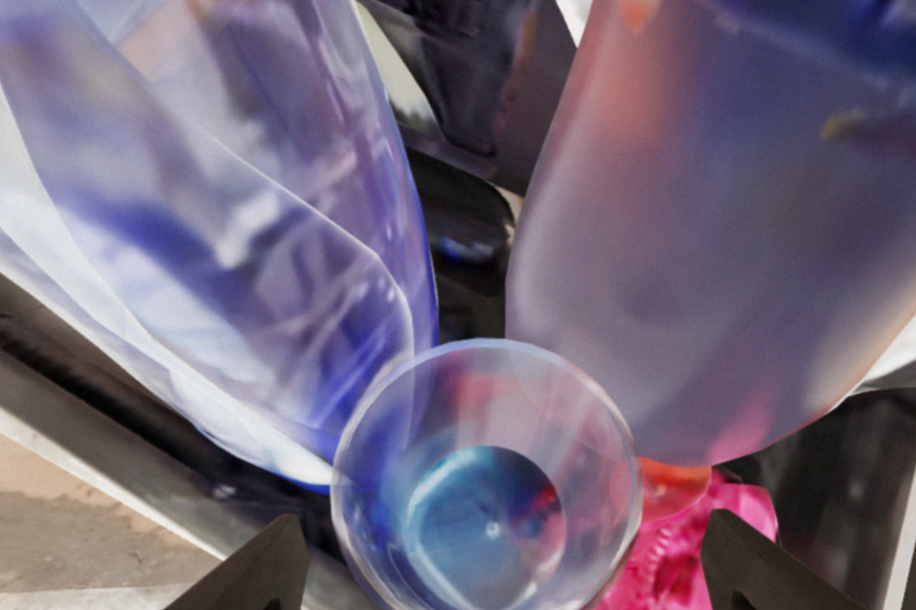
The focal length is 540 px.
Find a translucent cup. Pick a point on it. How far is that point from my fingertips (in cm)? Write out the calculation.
Where the fingertips would meet: pixel (504, 533), depth ≈ 10.9 cm
Translucent cup: pixel (452, 446), depth ≈ 18.5 cm
Forward = object depth - fingertip depth = 18.5 - 10.9 = 7.6 cm
Right of the fingertips ≈ -1.7 cm
Down from the fingertips ≈ -0.8 cm
Total distance = √(forward² + right² + down²) = √(7.6² + (-1.7)² + (-0.8)²) = 7.8 cm
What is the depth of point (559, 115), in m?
0.098
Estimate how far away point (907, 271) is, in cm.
7.2
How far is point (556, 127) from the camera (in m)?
0.100
